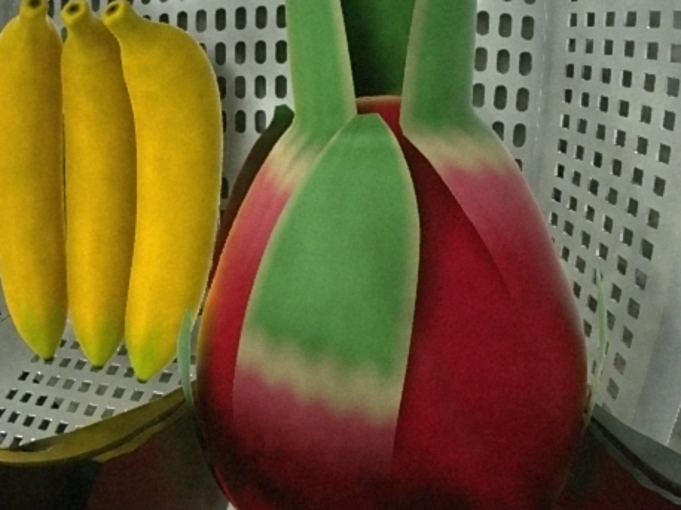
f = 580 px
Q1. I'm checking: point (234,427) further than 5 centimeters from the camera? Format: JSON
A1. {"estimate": true}

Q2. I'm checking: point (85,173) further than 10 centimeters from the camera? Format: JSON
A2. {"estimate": true}

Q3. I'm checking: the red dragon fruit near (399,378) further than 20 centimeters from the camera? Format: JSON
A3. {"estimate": false}

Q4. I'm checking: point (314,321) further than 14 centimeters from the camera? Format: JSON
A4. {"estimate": false}

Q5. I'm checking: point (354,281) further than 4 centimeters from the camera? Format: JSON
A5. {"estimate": true}

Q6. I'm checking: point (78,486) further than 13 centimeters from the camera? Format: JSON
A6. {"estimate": false}

